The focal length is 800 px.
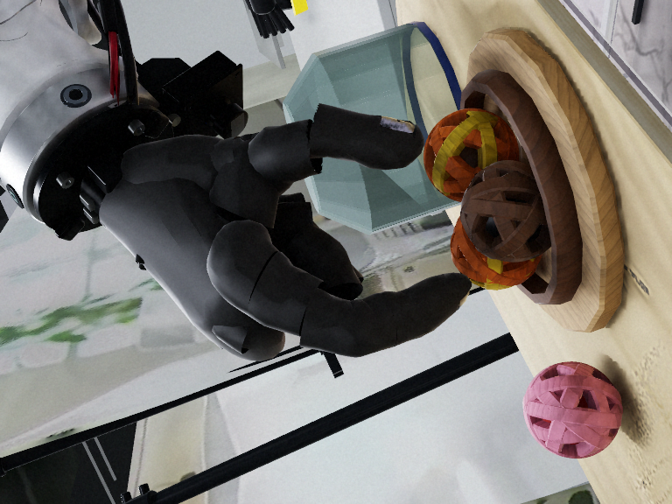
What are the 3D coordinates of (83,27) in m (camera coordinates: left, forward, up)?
(0.130, 0.410, 0.115)

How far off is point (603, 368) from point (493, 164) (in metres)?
0.112

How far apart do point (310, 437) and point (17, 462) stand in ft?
2.092

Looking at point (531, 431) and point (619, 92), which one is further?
point (531, 431)

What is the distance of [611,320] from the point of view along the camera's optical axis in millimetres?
334

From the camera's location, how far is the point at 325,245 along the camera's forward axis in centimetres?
34.6

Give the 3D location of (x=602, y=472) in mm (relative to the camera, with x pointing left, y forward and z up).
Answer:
(-138, 414, -115)

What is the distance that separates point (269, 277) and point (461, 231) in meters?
0.097

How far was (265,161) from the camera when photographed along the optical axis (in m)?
0.328

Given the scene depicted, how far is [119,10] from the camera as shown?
362 millimetres

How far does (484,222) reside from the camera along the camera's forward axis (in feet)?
1.047

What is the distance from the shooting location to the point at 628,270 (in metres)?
0.301

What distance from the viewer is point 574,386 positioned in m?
0.338

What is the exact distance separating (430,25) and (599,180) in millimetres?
203

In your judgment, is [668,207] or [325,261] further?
[325,261]

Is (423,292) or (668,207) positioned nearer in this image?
(668,207)

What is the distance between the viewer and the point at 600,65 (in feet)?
0.908
